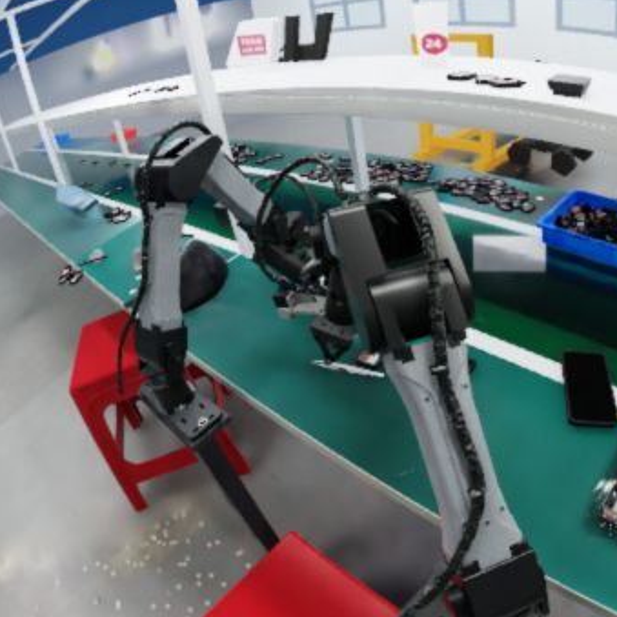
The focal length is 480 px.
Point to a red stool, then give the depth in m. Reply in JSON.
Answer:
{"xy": [290, 612], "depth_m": 0.722}

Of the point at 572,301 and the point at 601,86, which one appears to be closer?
the point at 601,86

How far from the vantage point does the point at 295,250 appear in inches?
37.24

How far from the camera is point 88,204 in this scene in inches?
74.27

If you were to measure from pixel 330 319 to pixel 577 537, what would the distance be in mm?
460

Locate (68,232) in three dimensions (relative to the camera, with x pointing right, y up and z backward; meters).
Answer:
(-1.001, 0.327, -1.812)

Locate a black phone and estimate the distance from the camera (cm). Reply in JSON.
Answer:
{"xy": [596, 395], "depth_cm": 61.7}

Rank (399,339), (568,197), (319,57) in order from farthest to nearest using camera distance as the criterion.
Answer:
(319,57), (568,197), (399,339)

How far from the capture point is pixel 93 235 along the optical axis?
1.68 m

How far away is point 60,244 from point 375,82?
1.45m

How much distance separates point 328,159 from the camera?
1.75m

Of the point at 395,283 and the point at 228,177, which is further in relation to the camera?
the point at 228,177

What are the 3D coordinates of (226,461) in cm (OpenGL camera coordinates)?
(-16.8, -29.4, -90.3)

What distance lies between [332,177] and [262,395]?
0.40 m

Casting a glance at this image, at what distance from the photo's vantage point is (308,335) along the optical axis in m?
0.90

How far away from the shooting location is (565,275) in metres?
0.90

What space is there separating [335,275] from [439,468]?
36.1cm

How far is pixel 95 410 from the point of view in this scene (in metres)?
1.31

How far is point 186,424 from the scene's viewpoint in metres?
0.75
